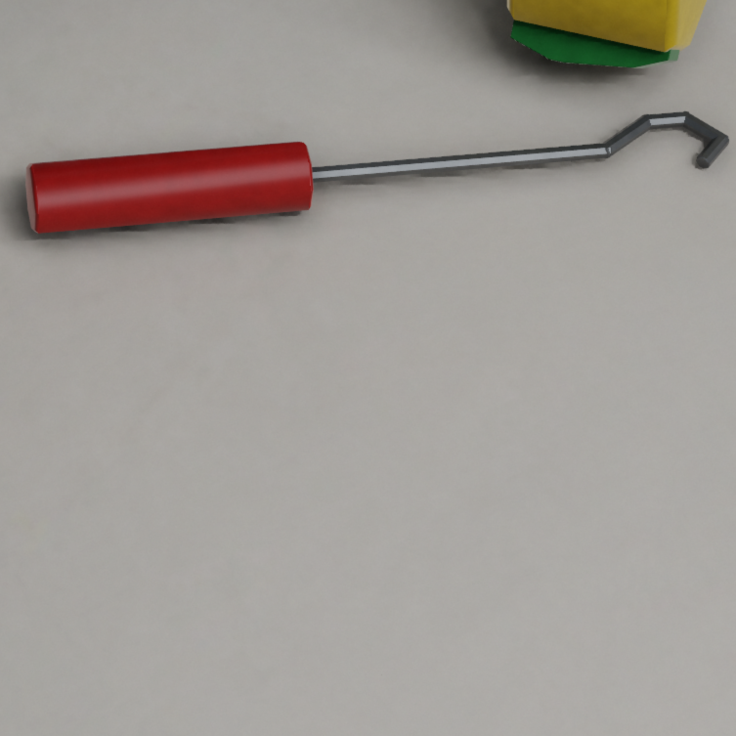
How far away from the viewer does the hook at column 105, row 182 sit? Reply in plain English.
Close to 884 mm.
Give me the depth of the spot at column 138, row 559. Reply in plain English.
Roughly 835 mm.
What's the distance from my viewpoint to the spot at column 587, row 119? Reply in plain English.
Looks like 934 mm.
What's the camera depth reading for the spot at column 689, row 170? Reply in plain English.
Looks like 924 mm.
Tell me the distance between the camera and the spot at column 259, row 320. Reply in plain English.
Somewhere near 885 mm.
